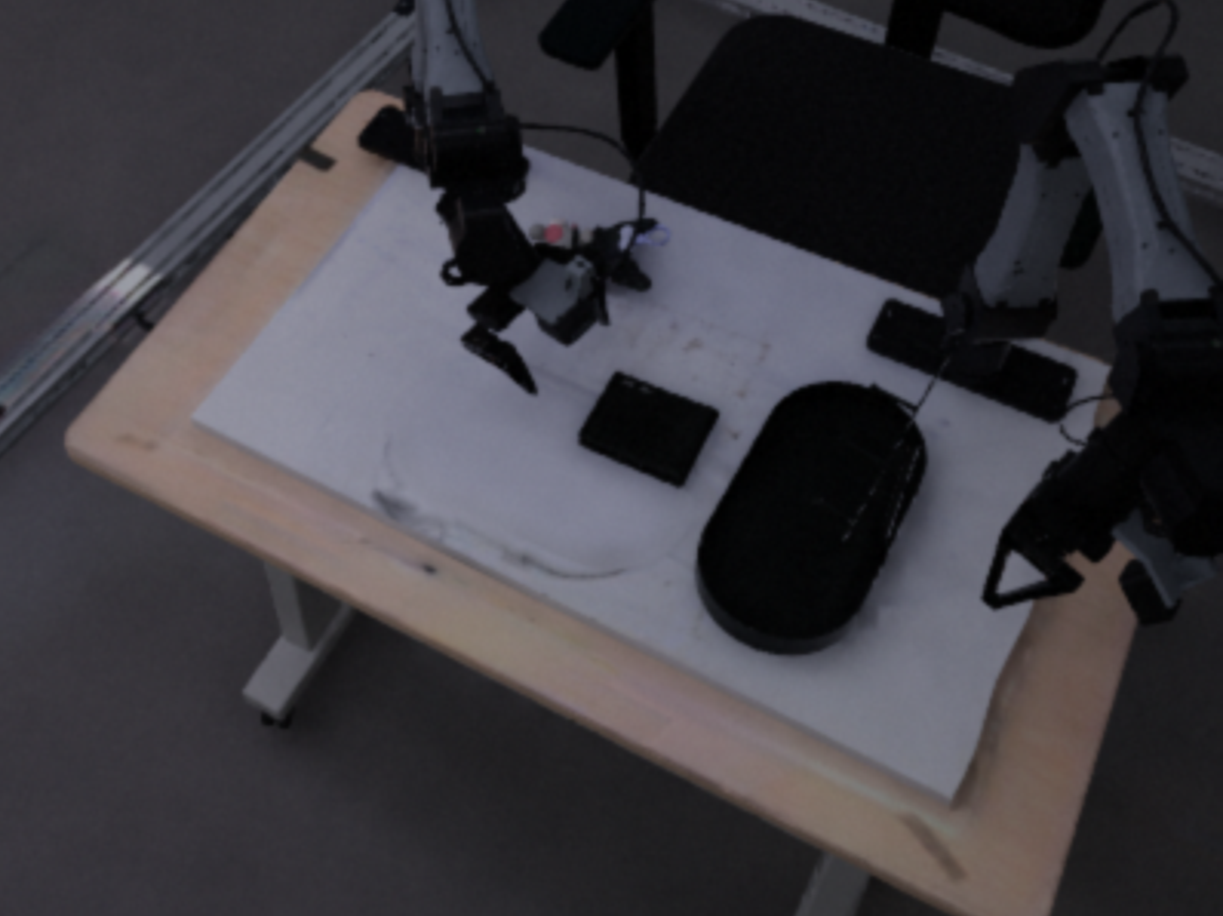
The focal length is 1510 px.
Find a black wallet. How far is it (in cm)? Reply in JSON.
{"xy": [646, 431], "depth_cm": 147.8}
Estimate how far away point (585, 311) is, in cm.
134.1
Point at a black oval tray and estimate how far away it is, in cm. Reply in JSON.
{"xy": [812, 560], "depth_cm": 139.1}
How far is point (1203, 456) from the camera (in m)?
1.051
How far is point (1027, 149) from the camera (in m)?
1.273
